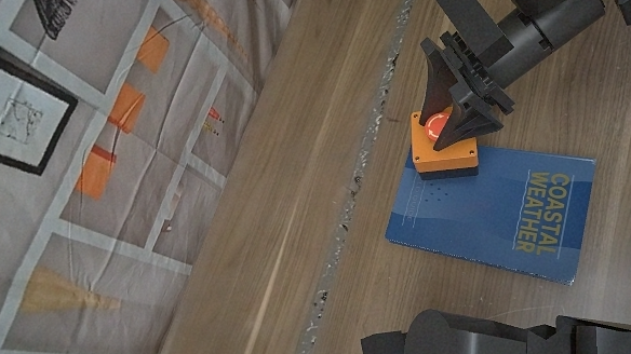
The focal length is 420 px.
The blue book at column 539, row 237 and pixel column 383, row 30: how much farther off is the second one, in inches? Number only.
10.4
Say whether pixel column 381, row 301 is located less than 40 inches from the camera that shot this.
Yes
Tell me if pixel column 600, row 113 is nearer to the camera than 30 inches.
Yes
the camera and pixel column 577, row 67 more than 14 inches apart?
Yes
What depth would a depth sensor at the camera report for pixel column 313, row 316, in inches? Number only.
25.1
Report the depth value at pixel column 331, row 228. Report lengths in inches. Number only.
26.8
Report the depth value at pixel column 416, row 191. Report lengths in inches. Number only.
24.1
